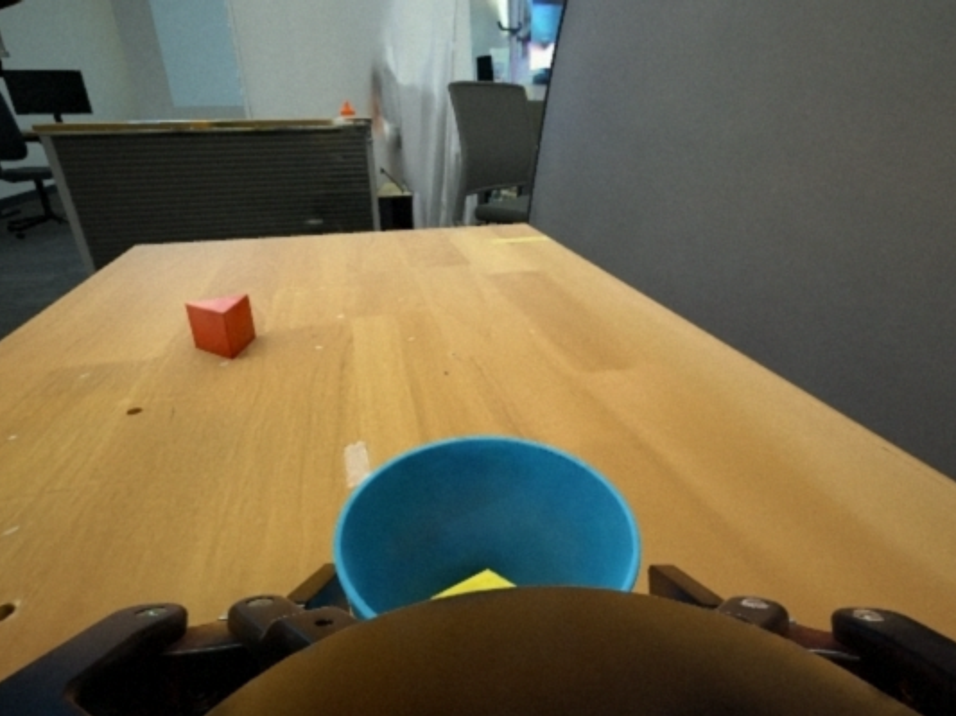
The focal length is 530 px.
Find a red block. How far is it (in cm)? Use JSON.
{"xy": [212, 320], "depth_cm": 41.2}
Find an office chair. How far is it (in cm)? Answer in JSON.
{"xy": [519, 209], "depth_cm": 197.2}
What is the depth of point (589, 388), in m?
0.38
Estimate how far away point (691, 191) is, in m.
0.78
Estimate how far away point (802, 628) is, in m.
0.11
